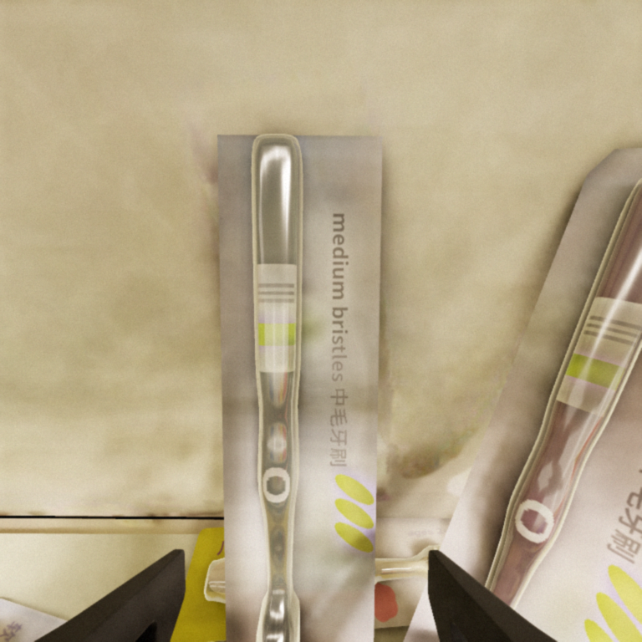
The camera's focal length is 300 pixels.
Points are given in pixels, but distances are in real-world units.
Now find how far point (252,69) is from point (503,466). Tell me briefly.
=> The Euclidean distance from point (503,466) to point (252,69) measures 6.1 inches.
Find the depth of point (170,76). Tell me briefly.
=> Point (170,76) appears at a camera distance of 3.6 inches.
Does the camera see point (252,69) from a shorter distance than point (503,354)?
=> Yes.
